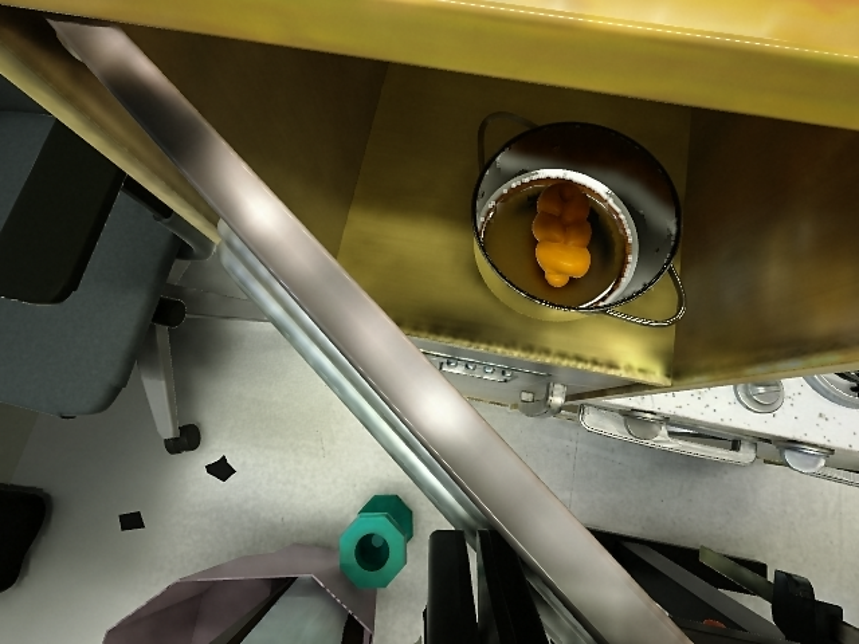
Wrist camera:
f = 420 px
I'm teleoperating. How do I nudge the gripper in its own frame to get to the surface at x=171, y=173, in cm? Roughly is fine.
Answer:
Left by 9 centimeters / up by 10 centimeters / forward by 6 centimeters
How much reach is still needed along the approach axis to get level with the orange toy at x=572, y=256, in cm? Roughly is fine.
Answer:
21 centimeters
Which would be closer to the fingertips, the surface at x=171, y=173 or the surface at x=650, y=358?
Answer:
The surface at x=171, y=173
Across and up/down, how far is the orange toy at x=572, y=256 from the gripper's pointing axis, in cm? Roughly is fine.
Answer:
Right by 9 centimeters / up by 9 centimeters
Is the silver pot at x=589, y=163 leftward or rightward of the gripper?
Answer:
Right
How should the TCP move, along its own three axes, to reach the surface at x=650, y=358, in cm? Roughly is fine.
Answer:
Right by 15 centimeters / up by 2 centimeters / forward by 22 centimeters
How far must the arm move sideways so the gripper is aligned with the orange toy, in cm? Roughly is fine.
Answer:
Right by 9 centimeters
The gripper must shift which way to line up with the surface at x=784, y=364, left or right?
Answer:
Right
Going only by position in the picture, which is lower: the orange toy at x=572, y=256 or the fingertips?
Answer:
The fingertips
